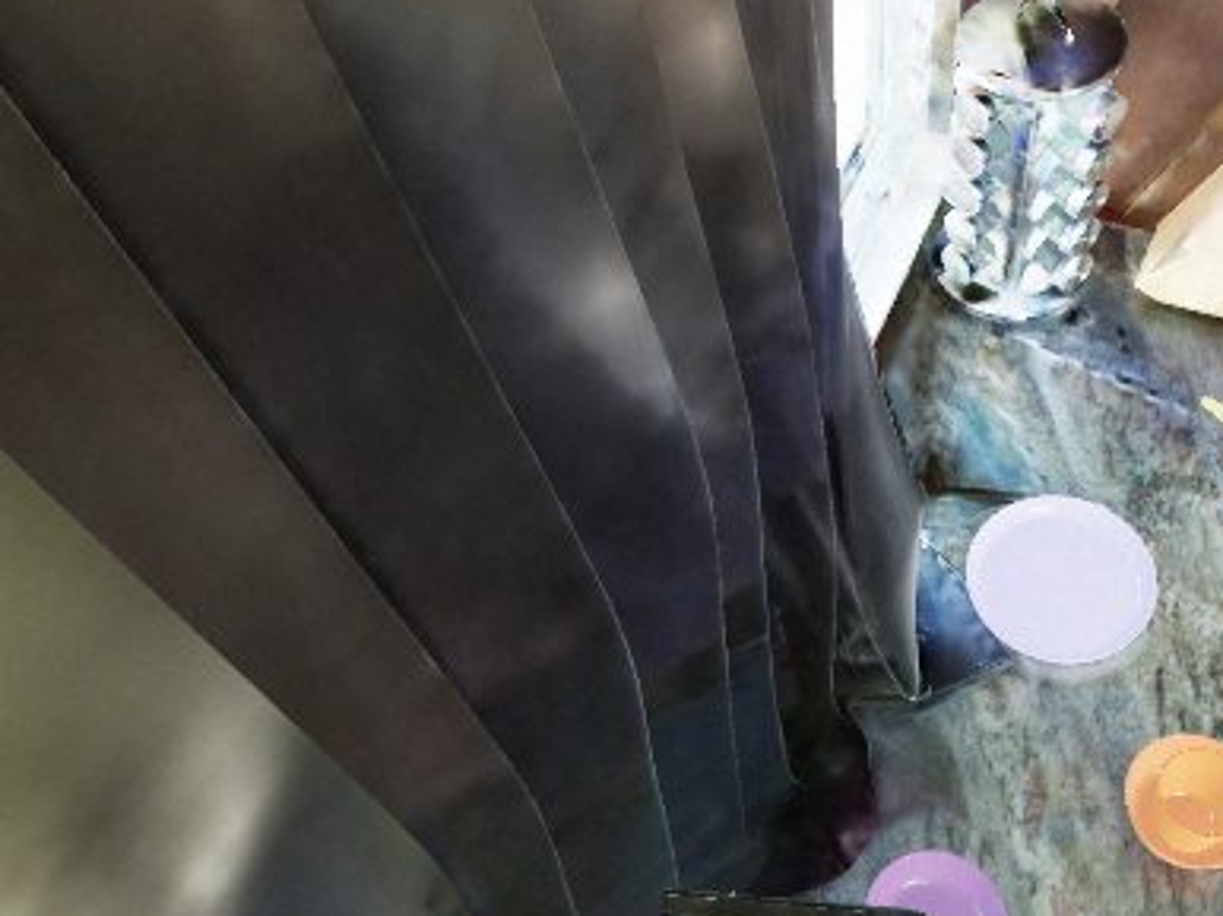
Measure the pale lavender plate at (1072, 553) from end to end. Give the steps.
Actual size ≈ 18.5 cm
Edge pixels: (967, 578), (1156, 578)
Size in the image = 1156 − 967 = 189 px
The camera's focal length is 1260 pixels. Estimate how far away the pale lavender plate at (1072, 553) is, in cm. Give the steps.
Depth = focal length × actual size / size in the image = 1260 × 18.5 / 189 = 123.3 cm
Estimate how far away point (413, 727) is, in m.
0.536
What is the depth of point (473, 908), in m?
0.701
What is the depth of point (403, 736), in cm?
53.6
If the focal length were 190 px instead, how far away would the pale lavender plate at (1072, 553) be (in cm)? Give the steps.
Depth = focal length × actual size / size in the image = 190 × 18.5 / 189 = 18.6 cm
